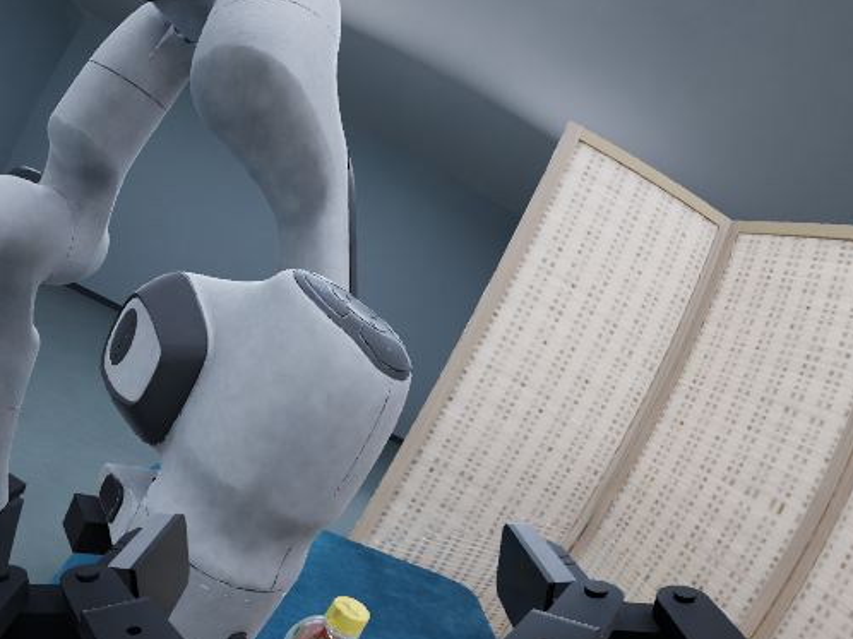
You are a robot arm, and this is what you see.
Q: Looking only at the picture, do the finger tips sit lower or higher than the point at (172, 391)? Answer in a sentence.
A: In the picture, the finger tips appear lower than the point at (172, 391).
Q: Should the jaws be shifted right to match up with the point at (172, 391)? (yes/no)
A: no
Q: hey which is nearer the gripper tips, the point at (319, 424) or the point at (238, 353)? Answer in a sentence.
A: The point at (319, 424) sits closer.
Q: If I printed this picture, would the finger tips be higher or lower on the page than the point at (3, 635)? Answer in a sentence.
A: The finger tips are higher in the picture.
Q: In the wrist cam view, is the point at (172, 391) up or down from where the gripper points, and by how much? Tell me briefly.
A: 2.9 centimeters up in the tool frame.
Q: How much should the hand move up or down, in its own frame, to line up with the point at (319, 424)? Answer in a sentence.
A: The gripper should go 2.0 centimeters up.
